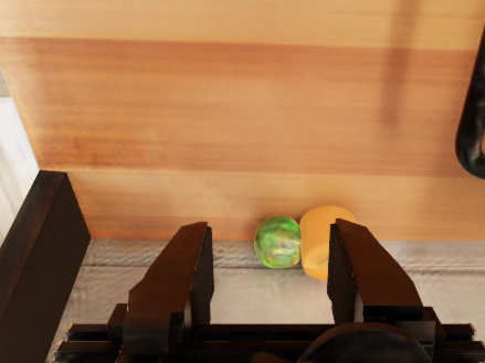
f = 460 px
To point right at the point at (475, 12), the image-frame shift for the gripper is up.
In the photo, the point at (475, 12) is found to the right of the gripper.
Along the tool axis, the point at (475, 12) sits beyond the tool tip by 0.035 meters.
